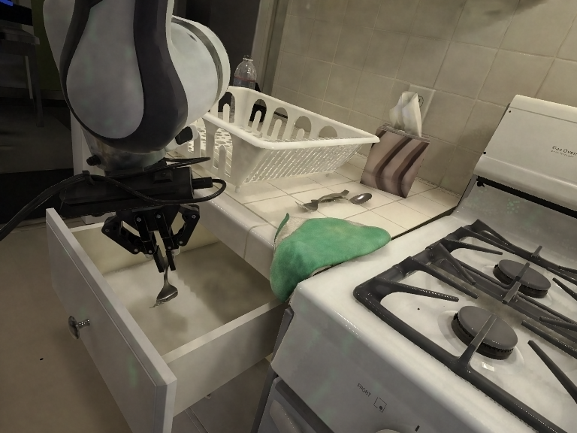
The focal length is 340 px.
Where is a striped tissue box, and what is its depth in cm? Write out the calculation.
Location: (392, 170)
Edge pixels: (385, 191), (404, 132)
Size in pixels = √((404 - 385)² + (191 - 132)²) = 62 px
True size ≈ 13.3 cm
Depth = focal length × true size / size in pixels = 340 × 13.3 / 62 = 72.9 cm
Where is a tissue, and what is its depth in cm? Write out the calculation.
Location: (400, 116)
Edge pixels: (389, 113), (420, 113)
Size in pixels = 420 - 389 = 31 px
True size ≈ 6.7 cm
Depth = focal length × true size / size in pixels = 340 × 6.7 / 31 = 73.5 cm
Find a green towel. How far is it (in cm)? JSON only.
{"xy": [339, 243], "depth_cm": 48.2}
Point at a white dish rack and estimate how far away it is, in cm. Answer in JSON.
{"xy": [247, 152], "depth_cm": 53.1}
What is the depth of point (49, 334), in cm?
131.1
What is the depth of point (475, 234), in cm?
61.7
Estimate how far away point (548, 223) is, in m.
0.685
